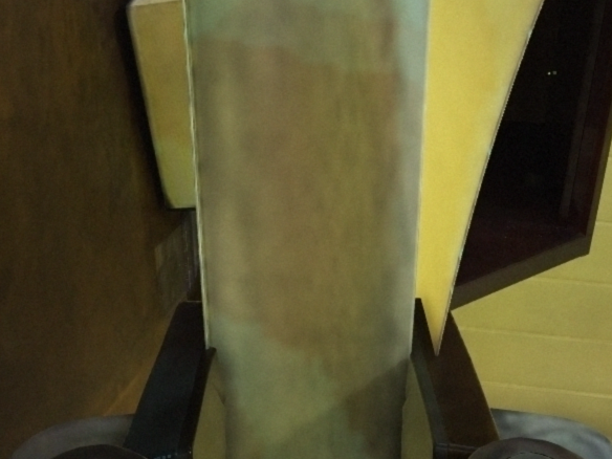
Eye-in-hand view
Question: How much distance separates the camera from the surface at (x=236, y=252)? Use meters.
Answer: ~0.088 m

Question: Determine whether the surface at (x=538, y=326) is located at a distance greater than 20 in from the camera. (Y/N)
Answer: Y

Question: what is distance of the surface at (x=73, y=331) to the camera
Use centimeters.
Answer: ~33.6 cm

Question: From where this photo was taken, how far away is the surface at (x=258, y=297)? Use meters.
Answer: ~0.090 m

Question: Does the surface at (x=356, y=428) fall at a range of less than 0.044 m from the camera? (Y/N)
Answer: N

